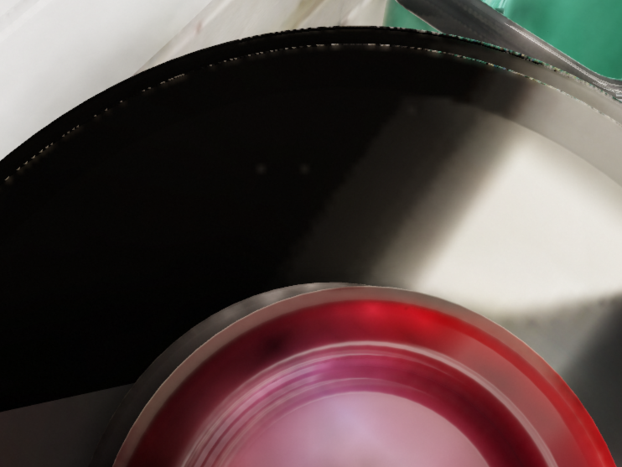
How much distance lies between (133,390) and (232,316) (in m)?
0.024

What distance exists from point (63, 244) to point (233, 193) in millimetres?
46

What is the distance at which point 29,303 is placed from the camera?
0.507 ft

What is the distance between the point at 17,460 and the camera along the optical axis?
0.446ft

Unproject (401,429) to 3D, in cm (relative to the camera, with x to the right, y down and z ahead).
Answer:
(1.5, 3.3, 9.9)

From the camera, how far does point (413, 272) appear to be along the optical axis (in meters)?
0.147

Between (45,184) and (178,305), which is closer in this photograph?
(178,305)

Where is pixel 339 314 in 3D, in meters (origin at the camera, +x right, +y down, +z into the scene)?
(0.005, 0.014, 0.103)

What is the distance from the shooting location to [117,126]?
0.582 feet

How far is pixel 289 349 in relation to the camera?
101mm

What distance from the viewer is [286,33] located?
0.206 meters

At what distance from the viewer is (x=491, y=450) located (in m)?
0.096

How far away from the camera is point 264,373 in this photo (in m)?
0.100

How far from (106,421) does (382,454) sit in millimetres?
71

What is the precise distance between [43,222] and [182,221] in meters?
0.038

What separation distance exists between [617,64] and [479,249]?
406mm

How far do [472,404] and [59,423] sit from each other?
9.4cm

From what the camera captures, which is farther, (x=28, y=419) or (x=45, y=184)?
(x=45, y=184)

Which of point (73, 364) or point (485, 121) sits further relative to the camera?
point (485, 121)

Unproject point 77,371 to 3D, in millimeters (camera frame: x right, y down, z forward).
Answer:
(-55, 33, 145)

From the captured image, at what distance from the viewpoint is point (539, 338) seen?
140 mm
